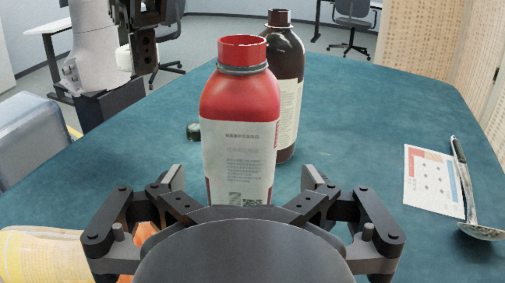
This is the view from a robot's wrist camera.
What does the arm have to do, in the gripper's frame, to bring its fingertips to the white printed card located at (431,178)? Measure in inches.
In the end effector's own frame, reaching the white printed card located at (431,178) takes a move of 10.5 inches right, 2.4 inches down and 4.0 inches forward.
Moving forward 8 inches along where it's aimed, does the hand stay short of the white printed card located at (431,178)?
No
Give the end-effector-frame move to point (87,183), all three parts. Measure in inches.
It's 8.0 inches left, 2.4 inches down and 4.0 inches forward.
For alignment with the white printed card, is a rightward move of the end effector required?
Yes
